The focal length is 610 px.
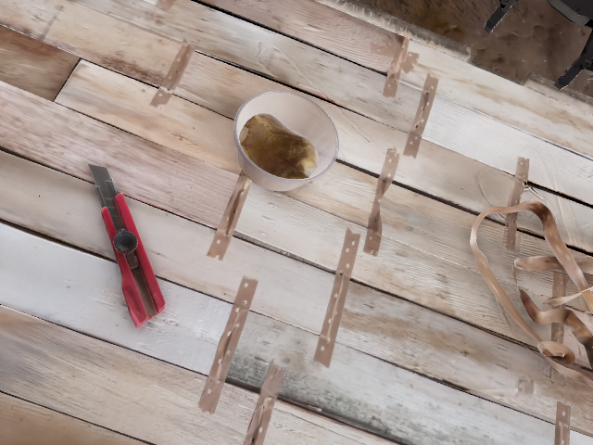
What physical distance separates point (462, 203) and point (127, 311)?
426 millimetres

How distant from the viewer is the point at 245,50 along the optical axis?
0.78 metres

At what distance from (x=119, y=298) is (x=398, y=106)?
16.88 inches

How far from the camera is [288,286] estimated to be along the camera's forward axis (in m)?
0.65

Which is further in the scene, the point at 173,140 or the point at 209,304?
the point at 173,140

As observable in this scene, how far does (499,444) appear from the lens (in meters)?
0.63

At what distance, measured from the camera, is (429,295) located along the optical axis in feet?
2.27

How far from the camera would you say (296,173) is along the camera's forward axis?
2.190 feet

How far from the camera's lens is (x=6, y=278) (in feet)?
1.94

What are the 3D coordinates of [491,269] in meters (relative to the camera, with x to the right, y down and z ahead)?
(0.235, 0.056, 0.734)

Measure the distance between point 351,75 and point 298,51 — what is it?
76 millimetres

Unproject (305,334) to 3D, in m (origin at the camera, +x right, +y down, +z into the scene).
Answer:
(0.009, 0.116, 0.633)

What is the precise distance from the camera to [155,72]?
731 mm

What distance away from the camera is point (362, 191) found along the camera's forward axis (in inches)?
29.14

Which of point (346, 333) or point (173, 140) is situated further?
point (173, 140)

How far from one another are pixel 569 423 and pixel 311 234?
347 mm

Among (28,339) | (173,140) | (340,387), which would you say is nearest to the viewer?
(28,339)
